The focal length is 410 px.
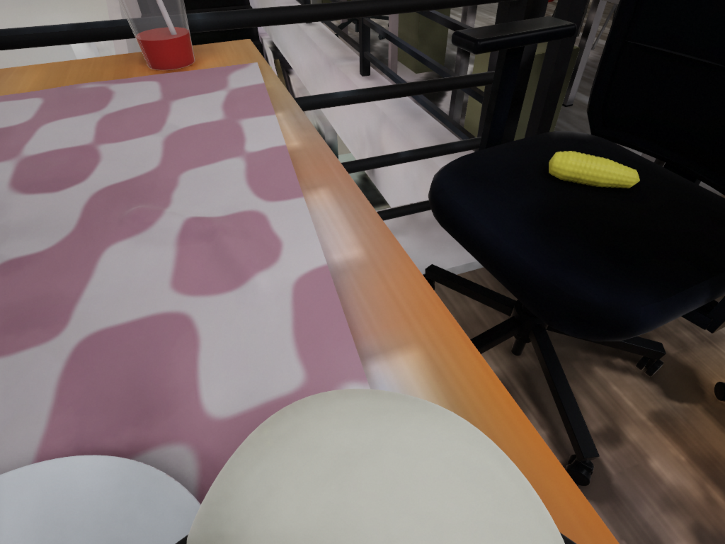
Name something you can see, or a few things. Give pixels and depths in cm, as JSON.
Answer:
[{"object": "yellow toy corn", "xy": [582, 172], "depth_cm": 76.2}, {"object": "office chair", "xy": [488, 195], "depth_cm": 77.8}]

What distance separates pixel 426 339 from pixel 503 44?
728mm

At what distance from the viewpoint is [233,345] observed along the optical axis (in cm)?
23.5

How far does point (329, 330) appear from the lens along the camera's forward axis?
0.242m

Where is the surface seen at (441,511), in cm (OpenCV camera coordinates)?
(1.4, 4.2, 7.3)

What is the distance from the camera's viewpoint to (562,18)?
1.061 metres

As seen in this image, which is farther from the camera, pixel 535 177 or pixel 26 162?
pixel 535 177

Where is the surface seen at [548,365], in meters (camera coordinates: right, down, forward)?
(0.427, 0.215, 0.946)

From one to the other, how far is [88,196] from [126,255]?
10.3cm

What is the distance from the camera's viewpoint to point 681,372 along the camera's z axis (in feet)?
3.556

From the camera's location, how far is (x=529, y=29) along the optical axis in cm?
78.2

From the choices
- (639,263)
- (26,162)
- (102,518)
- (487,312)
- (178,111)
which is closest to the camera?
(102,518)

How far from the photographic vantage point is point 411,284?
274 mm

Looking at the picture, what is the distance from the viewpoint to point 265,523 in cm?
7.4

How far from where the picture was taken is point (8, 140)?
1.428 ft

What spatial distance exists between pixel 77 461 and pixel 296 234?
18.7 centimetres

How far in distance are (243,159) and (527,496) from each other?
14.81 inches

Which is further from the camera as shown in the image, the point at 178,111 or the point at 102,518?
the point at 178,111
